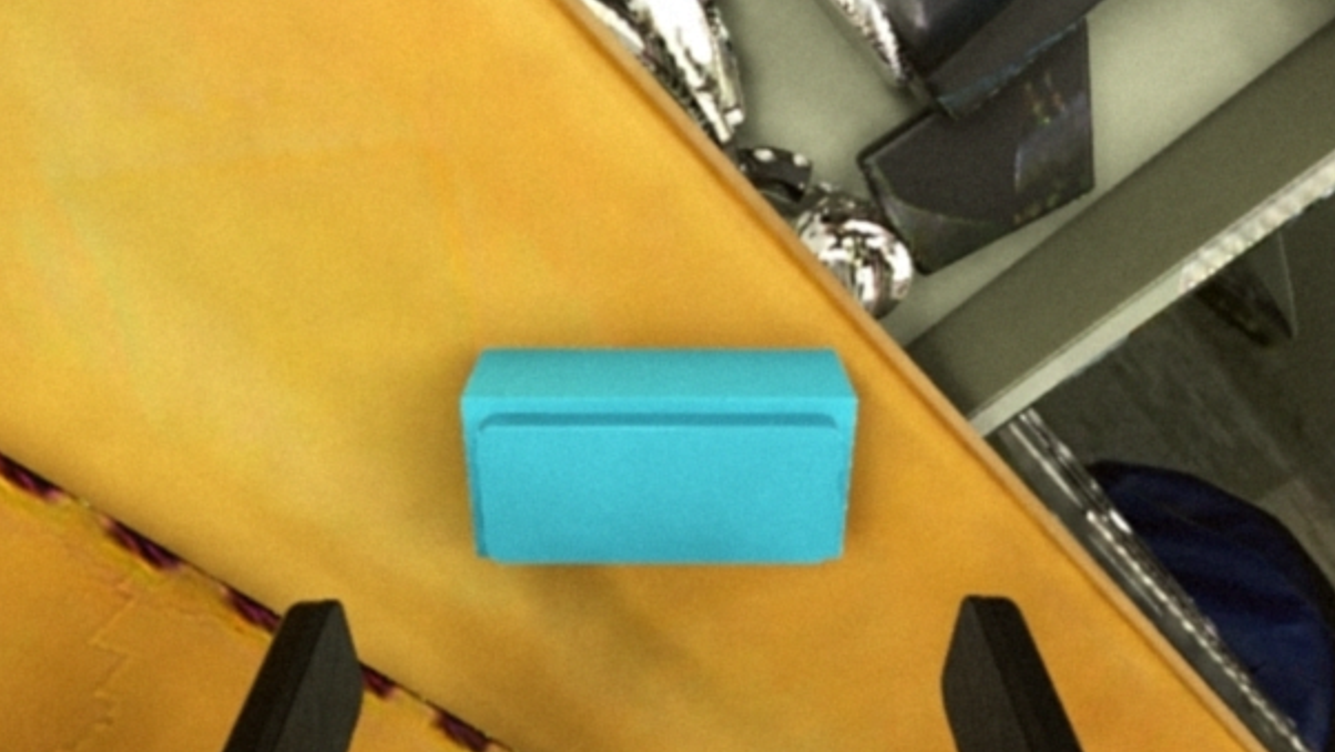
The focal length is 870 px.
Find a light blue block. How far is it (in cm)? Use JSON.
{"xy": [579, 462], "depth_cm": 13.8}
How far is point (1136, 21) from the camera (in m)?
0.28
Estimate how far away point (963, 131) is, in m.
0.28
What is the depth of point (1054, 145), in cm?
28.6
